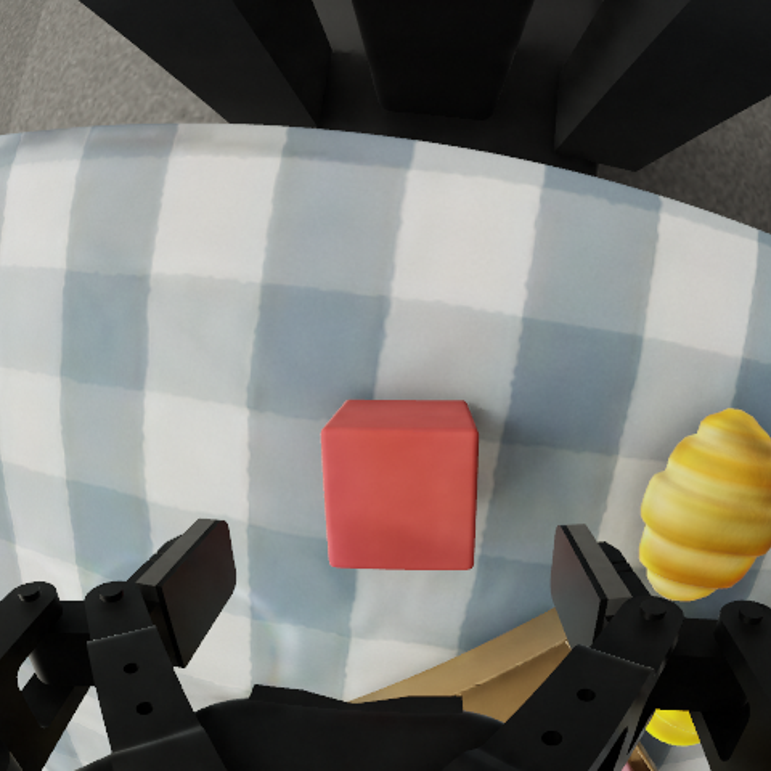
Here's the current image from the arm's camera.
What 3D move, in the hand's own frame, puts the fingertips on the red block seen at (421,485) in centimeters?
To get to the red block seen at (421,485): 0.8 centimeters to the right, 0.7 centimeters up and 2.9 centimeters forward.
Operator question: how far should I jog the arm left/right and up/down to center on point (134,322) in centimeters?
Approximately 12.2 centimeters to the left and 5.9 centimeters up.
Is the gripper's aim off point (225,368) by no more than 3.7 centimeters? Return a boolean.
false
How far apart are the jaw tips and point (81,595) in centimeters?
That's about 22.5 centimeters.
How far does point (134,322) lie from the point of view of this shot in centimeters?
Maybe 19.6 centimeters.
How far in the gripper's pointing direction does point (225,368) lie beyond the fingertips in centimeters?
Something like 7.9 centimeters.
